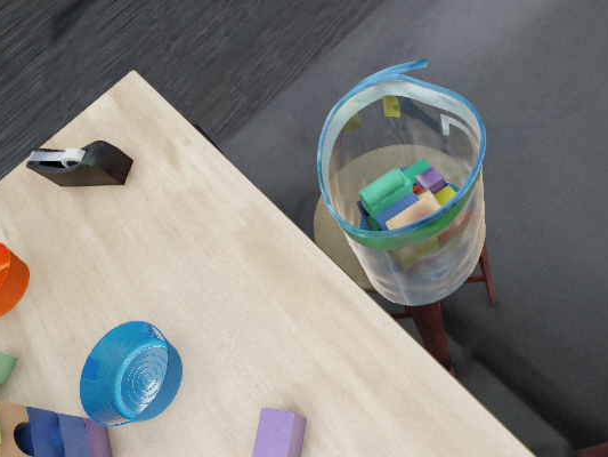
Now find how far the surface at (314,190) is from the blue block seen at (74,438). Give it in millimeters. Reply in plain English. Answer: Approximately 1466 millimeters.
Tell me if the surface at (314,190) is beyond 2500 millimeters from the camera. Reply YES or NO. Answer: NO.
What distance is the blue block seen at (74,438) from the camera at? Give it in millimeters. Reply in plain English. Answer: Roughly 528 millimeters.
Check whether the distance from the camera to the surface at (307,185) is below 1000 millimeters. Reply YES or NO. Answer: NO.
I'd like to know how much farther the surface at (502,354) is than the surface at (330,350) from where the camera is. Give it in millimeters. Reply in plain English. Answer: by 853 millimeters
